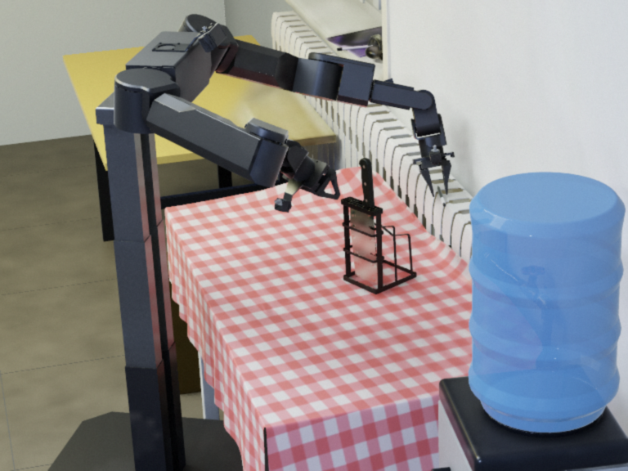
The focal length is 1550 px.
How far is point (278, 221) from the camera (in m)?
4.07
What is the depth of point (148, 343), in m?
3.64
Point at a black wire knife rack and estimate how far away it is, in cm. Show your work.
Location: (355, 206)
Edge pixels: (377, 206), (380, 292)
Size in the image = sqrt((380 - 377)^2 + (292 - 206)^2) = 86 px
Real size: about 21.1 cm
Depth = focal length * real size / size in the image = 1550 * 21.1 / 86 = 380.3 cm
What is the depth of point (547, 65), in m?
3.27
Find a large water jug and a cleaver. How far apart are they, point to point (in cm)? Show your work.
Large water jug: at (546, 273), depth: about 260.8 cm
Cleaver: at (367, 187), depth: about 356.2 cm
Difference across the image: about 32.0 cm
Depth difference = 356.2 - 260.8 = 95.4 cm
Total distance = sqrt(difference across the image^2 + depth difference^2) = sqrt(32.0^2 + 95.4^2) = 100.6 cm
